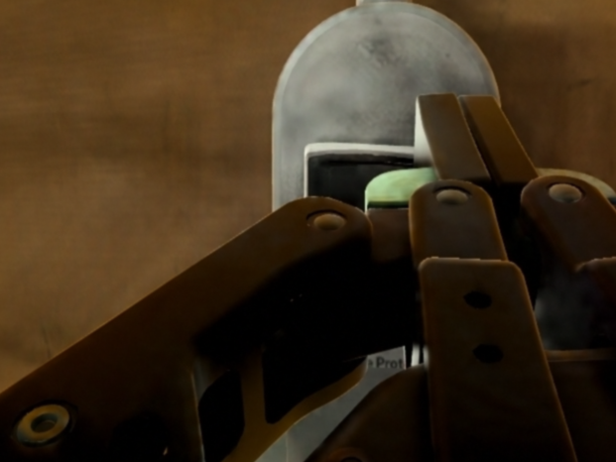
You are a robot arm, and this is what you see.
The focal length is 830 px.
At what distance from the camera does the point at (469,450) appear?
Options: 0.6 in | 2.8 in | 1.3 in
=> 2.8 in
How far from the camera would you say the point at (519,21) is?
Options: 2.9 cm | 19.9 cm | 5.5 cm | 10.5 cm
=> 19.9 cm
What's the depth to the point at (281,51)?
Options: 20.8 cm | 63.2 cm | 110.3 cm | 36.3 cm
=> 20.8 cm
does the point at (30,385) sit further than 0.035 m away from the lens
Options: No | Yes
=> Yes
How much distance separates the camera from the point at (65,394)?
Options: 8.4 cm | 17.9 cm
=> 8.4 cm
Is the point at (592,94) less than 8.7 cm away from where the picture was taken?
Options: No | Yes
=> No
